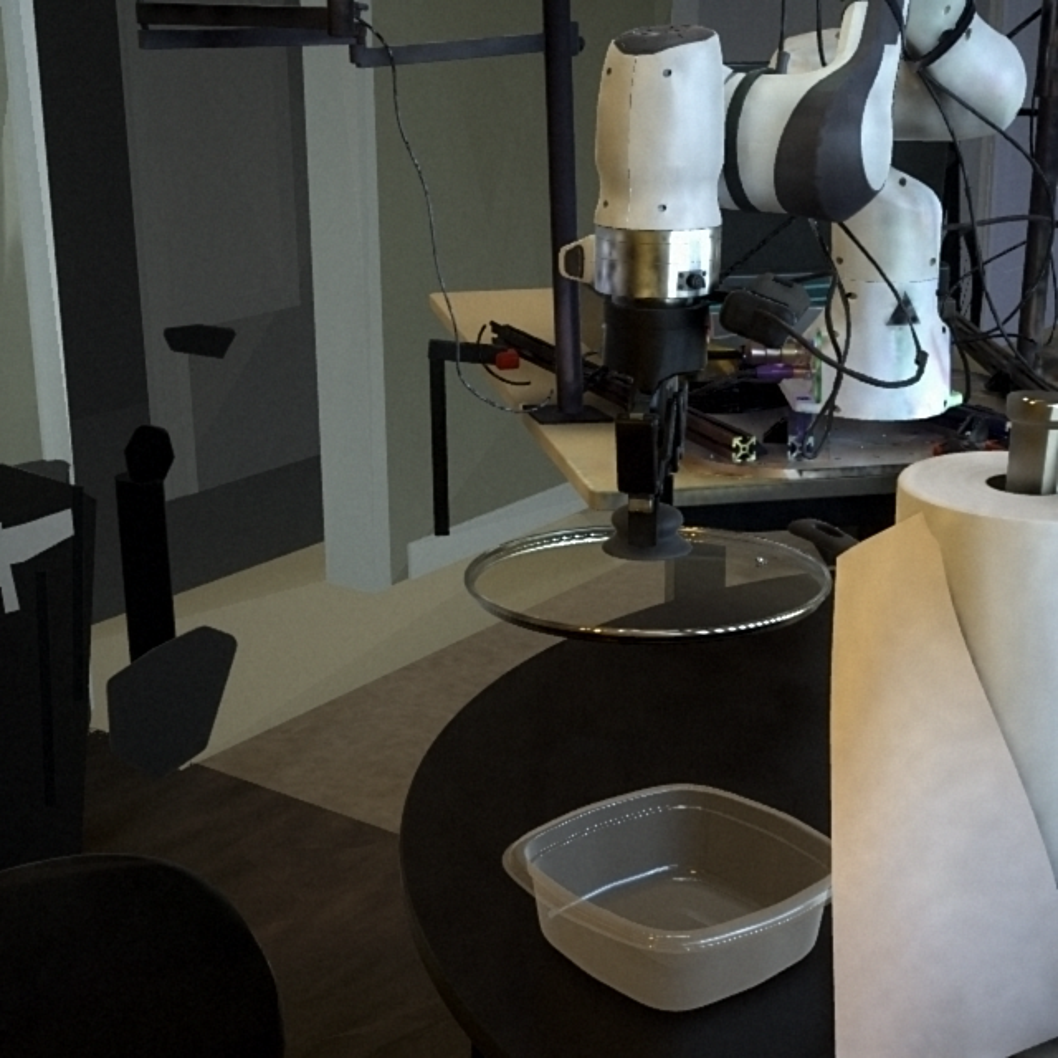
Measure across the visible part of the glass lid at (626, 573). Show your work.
Physical span ≈ 26.8 cm
Edges: (464, 573), (829, 573)
Span in the image = 829 - 464 = 365 px
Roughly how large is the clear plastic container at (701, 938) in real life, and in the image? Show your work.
Physical span ≈ 17.1 cm
Edges: (550, 942), (825, 836)
Span in the image = √((825 - 550)² + (942 - 836)²) = 295 px
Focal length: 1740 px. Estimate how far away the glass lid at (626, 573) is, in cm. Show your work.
Distance from the camera = focal length × physical span / span in the image = 1740 × 26.8 / 365 = 127.8 cm
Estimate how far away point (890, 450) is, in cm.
179.1
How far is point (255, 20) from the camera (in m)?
1.601
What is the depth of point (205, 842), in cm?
274.0
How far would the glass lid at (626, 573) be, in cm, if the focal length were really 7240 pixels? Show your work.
Distance from the camera = focal length × physical span / span in the image = 7240 × 26.8 / 365 = 531.6 cm
